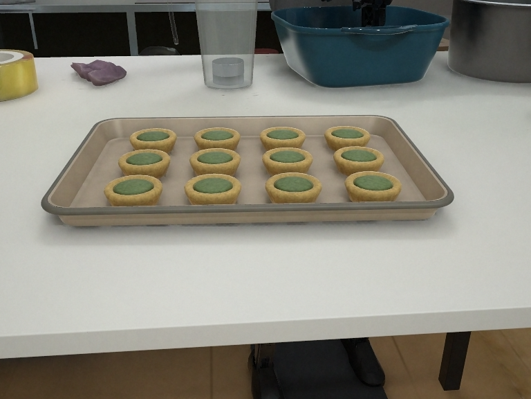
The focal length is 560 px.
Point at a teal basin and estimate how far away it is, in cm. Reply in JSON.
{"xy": [412, 45], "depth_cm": 81.3}
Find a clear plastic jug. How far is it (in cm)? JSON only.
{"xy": [224, 33], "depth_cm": 78.7}
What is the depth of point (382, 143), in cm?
62.7
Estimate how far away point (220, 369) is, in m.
1.45
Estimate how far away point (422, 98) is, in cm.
79.7
